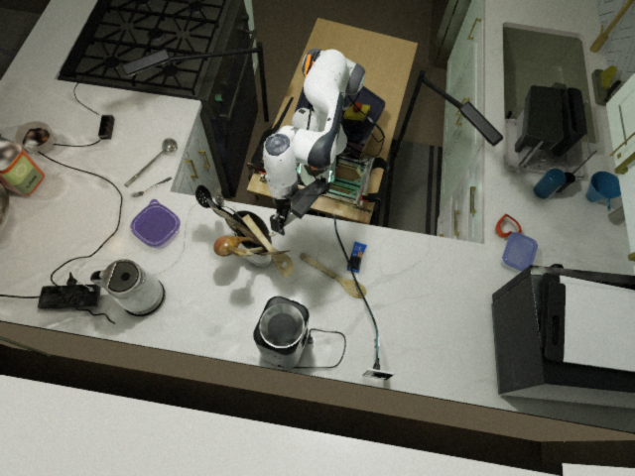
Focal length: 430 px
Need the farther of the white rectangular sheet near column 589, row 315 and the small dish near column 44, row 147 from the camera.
the small dish
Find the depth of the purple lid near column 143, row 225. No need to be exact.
6 feet
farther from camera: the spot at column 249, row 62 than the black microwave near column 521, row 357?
yes
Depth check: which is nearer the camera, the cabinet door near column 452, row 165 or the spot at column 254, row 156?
the spot at column 254, row 156
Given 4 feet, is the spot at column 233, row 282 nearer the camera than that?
no
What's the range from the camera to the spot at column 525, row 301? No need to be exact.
5 feet
